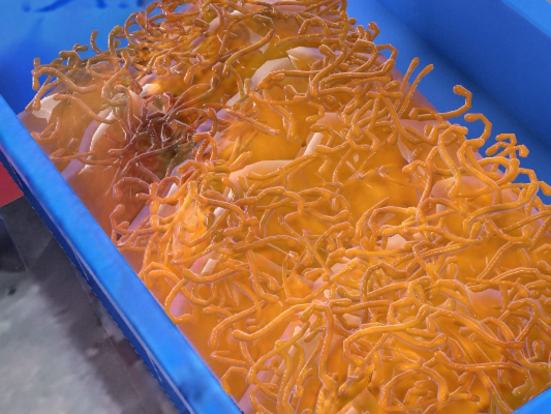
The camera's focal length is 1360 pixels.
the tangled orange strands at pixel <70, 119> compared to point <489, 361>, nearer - point <489, 361>
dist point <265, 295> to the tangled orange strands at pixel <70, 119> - 0.289 m
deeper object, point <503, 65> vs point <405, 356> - point <503, 65>
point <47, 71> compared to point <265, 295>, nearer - point <265, 295>
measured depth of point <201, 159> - 1.084 m
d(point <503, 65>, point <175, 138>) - 0.278 m
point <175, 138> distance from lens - 1.116 m
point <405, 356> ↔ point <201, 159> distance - 0.261 m
